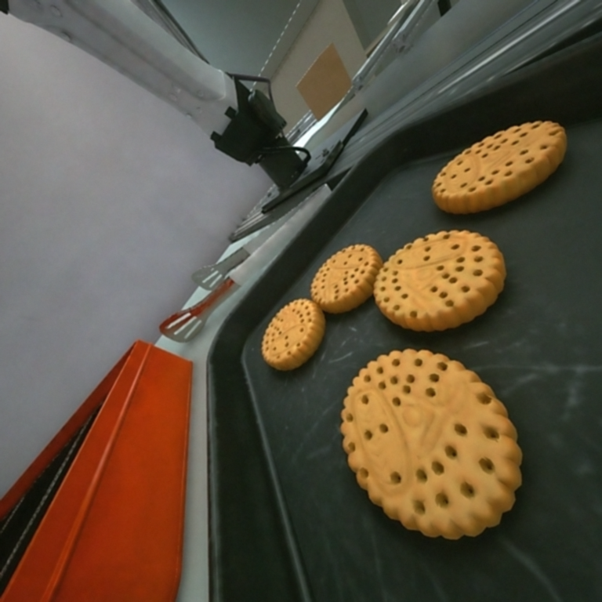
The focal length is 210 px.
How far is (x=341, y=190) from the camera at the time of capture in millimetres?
187

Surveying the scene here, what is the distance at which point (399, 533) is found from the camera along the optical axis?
61 millimetres

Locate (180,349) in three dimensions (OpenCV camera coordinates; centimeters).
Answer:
(-18.0, 7.3, 32.0)

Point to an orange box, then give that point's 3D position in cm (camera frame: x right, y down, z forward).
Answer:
(123,531), at (-8.4, 10.8, 10.1)

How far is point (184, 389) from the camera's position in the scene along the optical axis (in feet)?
0.68

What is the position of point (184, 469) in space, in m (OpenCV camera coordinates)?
(-0.078, 0.112, 0.143)

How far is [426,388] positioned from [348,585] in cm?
6.1

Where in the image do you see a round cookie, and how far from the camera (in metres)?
(455, 431), 0.057 metres

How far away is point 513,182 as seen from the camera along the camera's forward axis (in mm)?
90

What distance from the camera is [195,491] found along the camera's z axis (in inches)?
5.05

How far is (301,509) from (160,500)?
0.308 feet

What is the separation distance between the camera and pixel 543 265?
0.07 meters

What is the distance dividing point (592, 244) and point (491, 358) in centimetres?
4.9

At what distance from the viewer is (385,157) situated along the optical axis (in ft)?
0.59

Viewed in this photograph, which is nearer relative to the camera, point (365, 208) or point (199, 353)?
point (365, 208)

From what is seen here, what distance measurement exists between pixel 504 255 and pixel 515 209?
2.6 cm

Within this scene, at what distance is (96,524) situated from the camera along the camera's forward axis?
9.7 cm

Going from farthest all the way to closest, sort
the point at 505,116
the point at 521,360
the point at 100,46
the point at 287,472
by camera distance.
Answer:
the point at 100,46, the point at 505,116, the point at 287,472, the point at 521,360

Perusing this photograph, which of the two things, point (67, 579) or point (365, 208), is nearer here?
point (67, 579)
